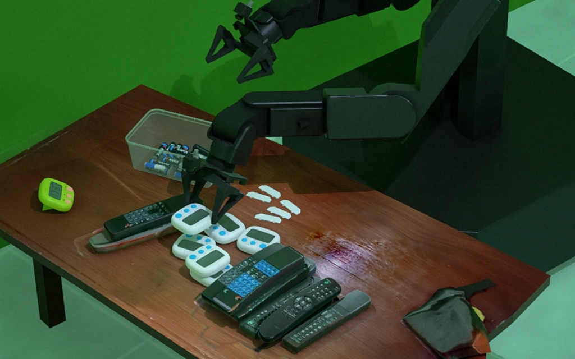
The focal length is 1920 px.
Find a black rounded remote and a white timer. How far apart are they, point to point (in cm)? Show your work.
Black rounded remote: pixel (274, 331), depth ≈ 338.0 cm
White timer: pixel (186, 221), depth ≈ 357.4 cm
Gap across the image ≈ 25.3 cm
Depth gap = 357.4 - 338.0 = 19.4 cm
Total distance = sqrt(gap across the image^2 + depth gap^2) = sqrt(25.3^2 + 19.4^2) = 31.9 cm
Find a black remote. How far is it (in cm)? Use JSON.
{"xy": [286, 281], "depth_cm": 347.3}
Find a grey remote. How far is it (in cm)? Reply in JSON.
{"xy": [358, 302], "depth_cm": 346.1}
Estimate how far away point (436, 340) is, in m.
3.372
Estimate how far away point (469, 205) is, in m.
3.838
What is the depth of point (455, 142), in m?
4.014
